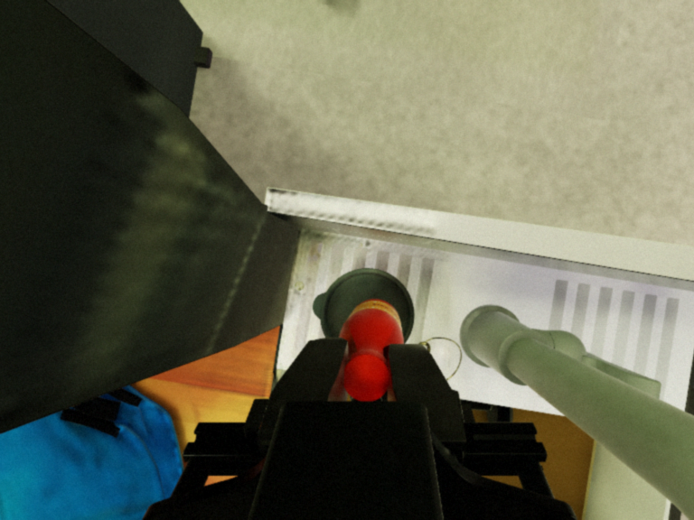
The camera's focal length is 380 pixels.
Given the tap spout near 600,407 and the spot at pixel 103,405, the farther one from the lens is the spot at pixel 103,405.
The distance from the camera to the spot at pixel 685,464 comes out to 93 millimeters.
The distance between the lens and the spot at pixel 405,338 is 245 millimeters.
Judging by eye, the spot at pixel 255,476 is 82 millimeters from the camera.
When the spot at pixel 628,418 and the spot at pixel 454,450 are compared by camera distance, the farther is the spot at pixel 628,418.
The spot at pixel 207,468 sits 104 millimeters from the camera.
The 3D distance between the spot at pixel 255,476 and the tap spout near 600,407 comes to 122 millimeters.
